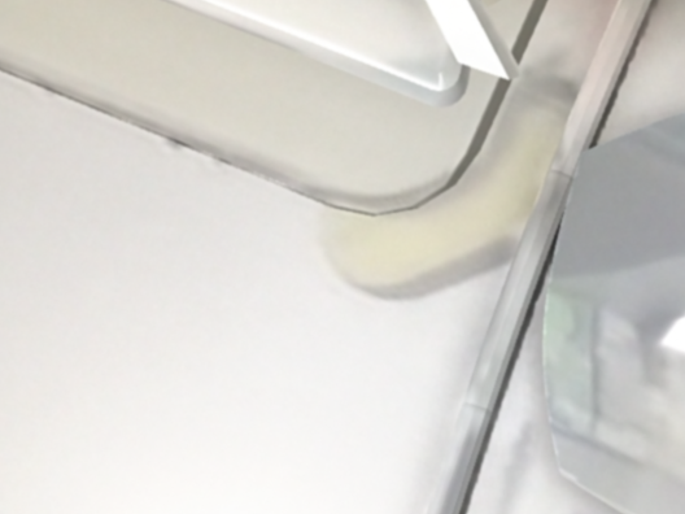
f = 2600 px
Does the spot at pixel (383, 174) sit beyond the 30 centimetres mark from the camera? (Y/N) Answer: Y
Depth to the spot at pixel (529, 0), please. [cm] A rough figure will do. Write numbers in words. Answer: thirty-eight centimetres
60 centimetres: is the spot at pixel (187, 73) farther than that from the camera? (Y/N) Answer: N
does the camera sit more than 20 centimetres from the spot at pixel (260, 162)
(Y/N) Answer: Y
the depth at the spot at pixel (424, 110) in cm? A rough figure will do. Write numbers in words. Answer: thirty-eight centimetres
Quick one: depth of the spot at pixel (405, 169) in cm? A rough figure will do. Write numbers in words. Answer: thirty-eight centimetres
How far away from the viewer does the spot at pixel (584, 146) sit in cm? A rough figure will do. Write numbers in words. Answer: thirty-seven centimetres
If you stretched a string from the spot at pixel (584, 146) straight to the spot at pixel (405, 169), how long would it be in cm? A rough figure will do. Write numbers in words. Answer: three centimetres
